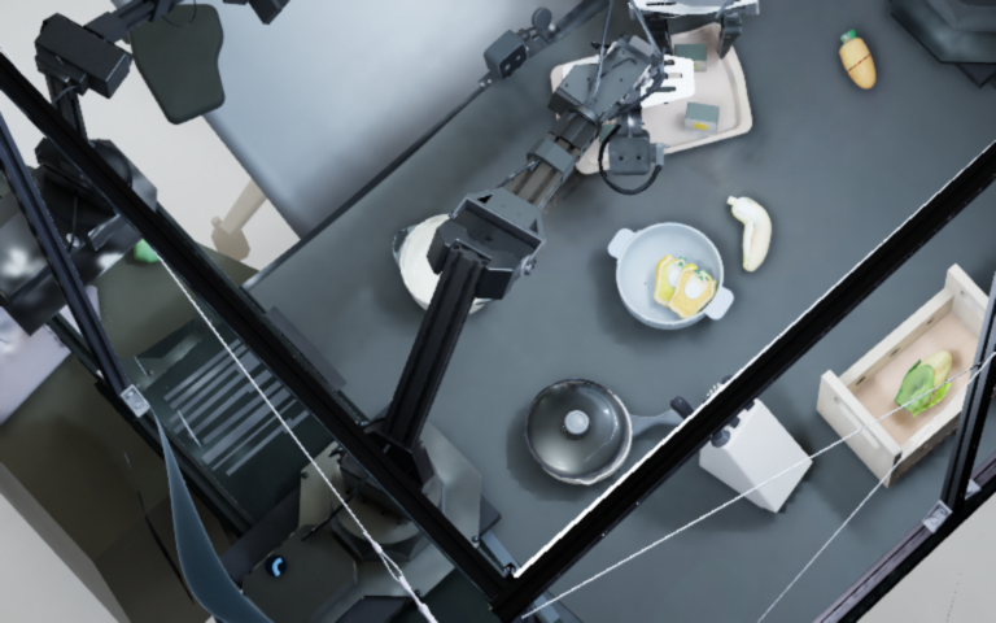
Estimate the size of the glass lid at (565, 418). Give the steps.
True size: about 11.6 cm
Edge pixels: (539, 392), (611, 464)
Apparent size = sqrt((611 - 539)^2 + (464 - 392)^2) = 102 px
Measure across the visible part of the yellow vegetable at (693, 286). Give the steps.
True size: about 5.8 cm
Edge pixels: (671, 308), (706, 274)
Apparent size = sqrt((706 - 671)^2 + (308 - 274)^2) = 49 px
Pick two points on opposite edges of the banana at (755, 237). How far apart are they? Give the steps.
True size: about 7.9 cm
Edge pixels: (745, 197), (761, 261)
Apparent size = sqrt((761 - 745)^2 + (261 - 197)^2) = 66 px
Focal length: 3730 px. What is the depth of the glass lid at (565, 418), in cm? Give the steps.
Distance from the camera = focal length * true size / apparent size = 3730 * 11.6 / 102 = 424.2 cm
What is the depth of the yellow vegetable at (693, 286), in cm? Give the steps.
Distance from the camera = focal length * true size / apparent size = 3730 * 5.8 / 49 = 441.5 cm
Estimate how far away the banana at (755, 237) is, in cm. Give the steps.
Distance from the camera = focal length * true size / apparent size = 3730 * 7.9 / 66 = 446.5 cm
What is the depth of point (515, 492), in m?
4.264
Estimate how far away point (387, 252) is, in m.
4.361
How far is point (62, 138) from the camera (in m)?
3.045
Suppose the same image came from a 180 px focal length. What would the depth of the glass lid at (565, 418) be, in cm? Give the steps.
Distance from the camera = focal length * true size / apparent size = 180 * 11.6 / 102 = 20.5 cm
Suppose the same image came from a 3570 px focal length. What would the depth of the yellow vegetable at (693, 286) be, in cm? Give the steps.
Distance from the camera = focal length * true size / apparent size = 3570 * 5.8 / 49 = 422.6 cm
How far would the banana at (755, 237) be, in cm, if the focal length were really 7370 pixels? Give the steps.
Distance from the camera = focal length * true size / apparent size = 7370 * 7.9 / 66 = 882.2 cm
